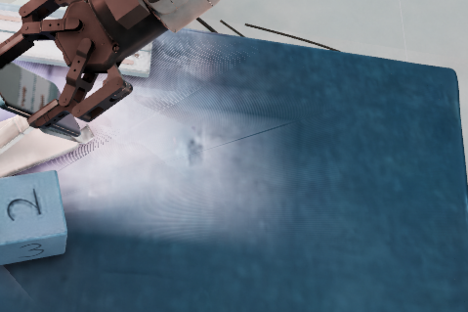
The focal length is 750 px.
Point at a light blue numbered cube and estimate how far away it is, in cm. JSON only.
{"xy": [35, 235], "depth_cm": 74.1}
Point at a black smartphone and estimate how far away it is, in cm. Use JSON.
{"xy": [25, 99], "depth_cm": 73.8}
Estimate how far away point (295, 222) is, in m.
0.877
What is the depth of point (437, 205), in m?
0.925
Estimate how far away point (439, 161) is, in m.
0.957
